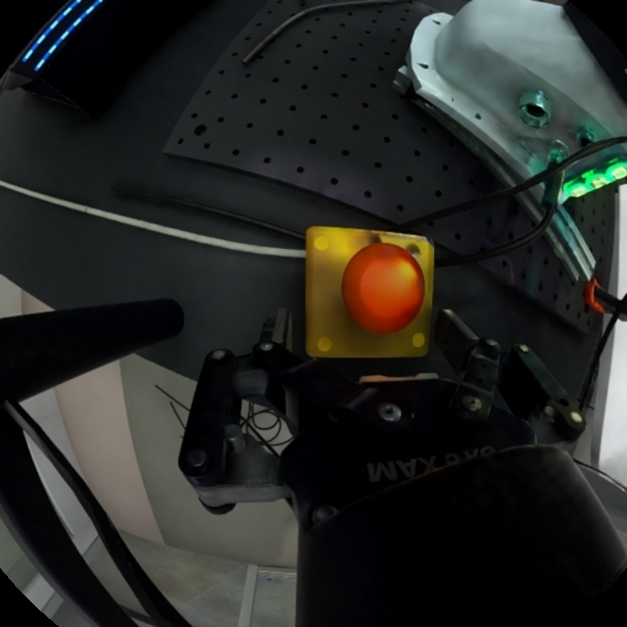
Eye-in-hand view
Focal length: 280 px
Q: Estimate depth: pixel (x=489, y=329). (Unit: centimeters)
A: Approx. 20.6 cm.
Q: How far left or right should I steer the arm to line up with pixel (x=571, y=190) in centimeters?
A: Right 17.8 cm.
Q: Is pixel (x=35, y=285) sitting left or right of the fingertips?
A: Left.
Q: distance left right from fingers to pixel (x=489, y=329) in centimeters?
A: Right 12.1 cm.
Q: Tell me how far into the scene pixel (x=35, y=285) sits, measured from the camera. (Unit: centimeters)
A: Approx. 19.2 cm.
Q: Looking down the gripper's axis, how far ahead of the tips is pixel (x=571, y=190) in centimeters?
A: Approx. 1.6 cm.
Q: Vertical misalignment, gripper frame, to pixel (x=35, y=285): how much and which way in centimeters?
A: Up 1.6 cm.
Q: How far is pixel (x=489, y=329) displaced vertically from the end effector's aim, in the end effector frame in centimeters?
A: Down 2.9 cm.
